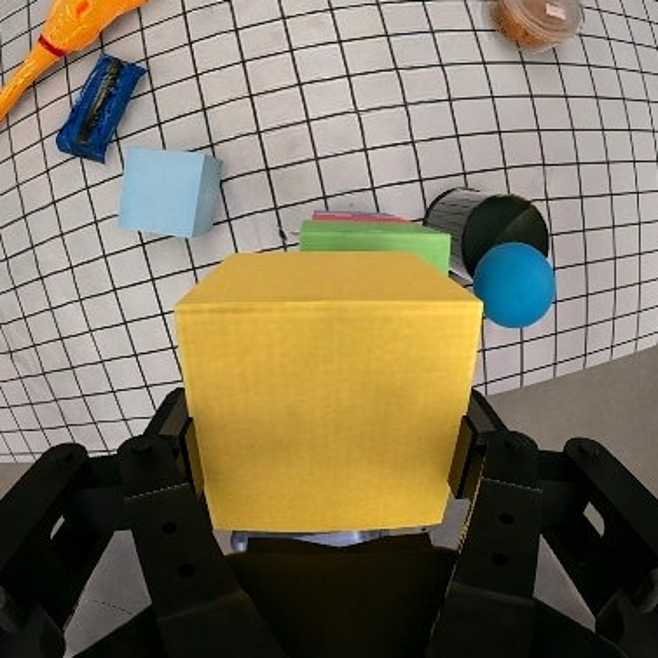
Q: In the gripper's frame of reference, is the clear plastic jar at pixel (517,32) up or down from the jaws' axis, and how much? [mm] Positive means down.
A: -238
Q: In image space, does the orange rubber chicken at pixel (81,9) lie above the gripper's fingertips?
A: yes
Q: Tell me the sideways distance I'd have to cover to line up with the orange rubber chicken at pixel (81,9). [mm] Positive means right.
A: -219
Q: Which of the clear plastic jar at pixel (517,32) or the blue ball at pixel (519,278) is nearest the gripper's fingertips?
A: blue ball
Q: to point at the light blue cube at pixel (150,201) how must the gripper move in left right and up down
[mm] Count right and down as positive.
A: -135, -58
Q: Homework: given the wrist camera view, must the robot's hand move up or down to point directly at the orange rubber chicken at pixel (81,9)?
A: up
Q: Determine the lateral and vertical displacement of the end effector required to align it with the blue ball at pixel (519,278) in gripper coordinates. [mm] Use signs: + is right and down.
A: 132, -14
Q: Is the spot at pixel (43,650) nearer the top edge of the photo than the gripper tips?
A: no
